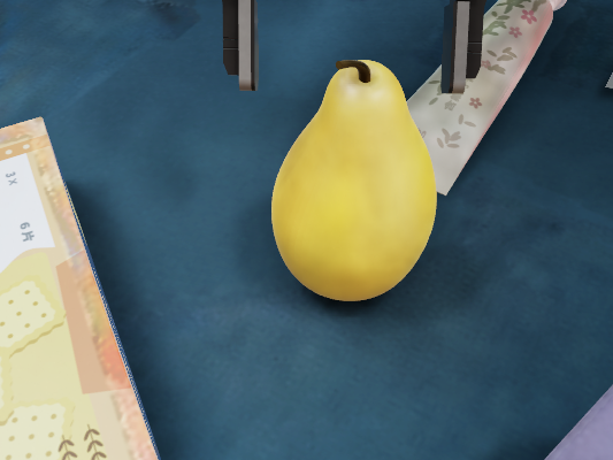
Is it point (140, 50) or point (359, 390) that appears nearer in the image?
point (359, 390)

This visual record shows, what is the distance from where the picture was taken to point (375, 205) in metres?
0.300

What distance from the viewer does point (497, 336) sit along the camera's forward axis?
338mm

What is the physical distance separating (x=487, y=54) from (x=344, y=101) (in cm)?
16.9

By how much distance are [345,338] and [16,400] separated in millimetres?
139

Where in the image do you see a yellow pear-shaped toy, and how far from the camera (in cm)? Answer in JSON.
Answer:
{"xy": [381, 214], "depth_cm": 30.2}

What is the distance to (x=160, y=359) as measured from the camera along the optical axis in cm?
33.1

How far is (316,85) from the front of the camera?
44.3 cm

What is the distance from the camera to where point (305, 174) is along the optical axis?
0.309 meters

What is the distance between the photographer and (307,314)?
0.345 m

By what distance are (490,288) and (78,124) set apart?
0.241 m

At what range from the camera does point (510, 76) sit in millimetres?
422

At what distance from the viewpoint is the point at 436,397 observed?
32.0 cm

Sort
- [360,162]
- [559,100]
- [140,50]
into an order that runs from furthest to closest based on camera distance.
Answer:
[140,50] > [559,100] > [360,162]

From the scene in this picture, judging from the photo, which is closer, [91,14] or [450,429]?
[450,429]

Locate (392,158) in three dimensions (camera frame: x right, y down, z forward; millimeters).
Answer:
(34, -29, 297)

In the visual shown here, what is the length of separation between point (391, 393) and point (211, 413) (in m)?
0.077

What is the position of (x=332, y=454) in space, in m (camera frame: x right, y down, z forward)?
(0.011, 0.091, 0.304)
